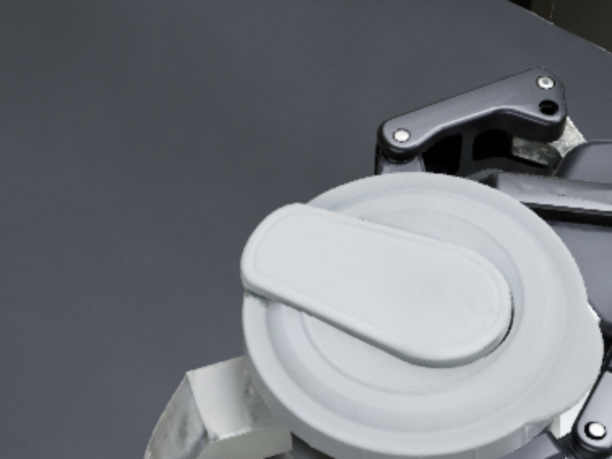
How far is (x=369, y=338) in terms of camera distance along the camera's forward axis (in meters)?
0.381

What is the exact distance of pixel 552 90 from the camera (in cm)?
46.2

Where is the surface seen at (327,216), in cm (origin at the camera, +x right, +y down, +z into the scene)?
(0.5, -0.3, 40.5)

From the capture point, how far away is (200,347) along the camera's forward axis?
74.2 cm

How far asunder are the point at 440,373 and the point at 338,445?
30mm

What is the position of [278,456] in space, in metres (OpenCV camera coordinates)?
(-0.008, 0.062, 0.421)

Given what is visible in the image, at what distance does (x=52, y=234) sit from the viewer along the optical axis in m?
0.785

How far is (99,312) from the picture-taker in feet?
2.478

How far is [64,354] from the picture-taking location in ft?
2.428

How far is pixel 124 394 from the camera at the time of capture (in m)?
0.726

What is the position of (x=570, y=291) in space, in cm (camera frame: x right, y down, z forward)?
(6.6, 1.6, 39.3)

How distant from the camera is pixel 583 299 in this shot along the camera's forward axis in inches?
15.42

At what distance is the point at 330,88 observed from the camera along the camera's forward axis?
846 millimetres
